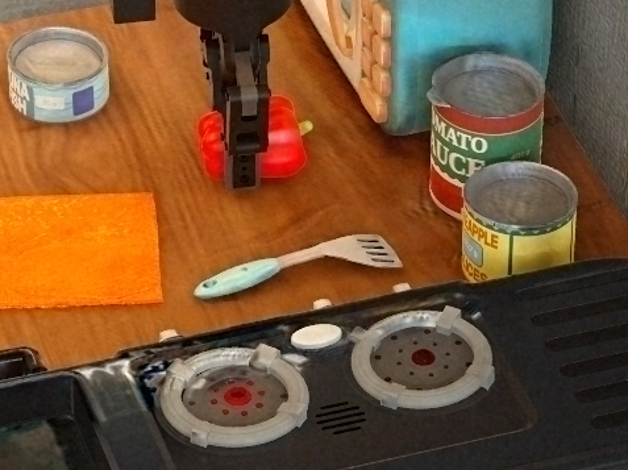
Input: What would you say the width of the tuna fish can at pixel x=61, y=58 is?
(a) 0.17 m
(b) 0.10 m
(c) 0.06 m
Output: (c) 0.06 m
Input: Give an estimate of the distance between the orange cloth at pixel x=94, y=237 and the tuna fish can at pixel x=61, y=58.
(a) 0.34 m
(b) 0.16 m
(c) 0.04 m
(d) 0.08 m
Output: (b) 0.16 m
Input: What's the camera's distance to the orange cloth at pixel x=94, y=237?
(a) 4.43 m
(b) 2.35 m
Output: (b) 2.35 m
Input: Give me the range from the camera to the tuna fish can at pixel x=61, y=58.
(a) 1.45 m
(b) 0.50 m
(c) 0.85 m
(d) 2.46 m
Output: (d) 2.46 m
